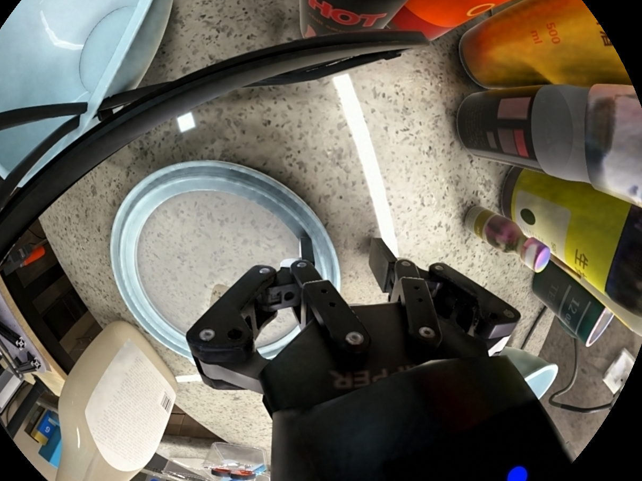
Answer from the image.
The off-center distance of the point at (352, 260) from the gripper centerline is 0.01 m to the right.
The distance from the camera to the point at (352, 260) is 0.18 m.
In the gripper frame, the vertical correction needed to align with the point at (69, 269) is 0.03 m down.
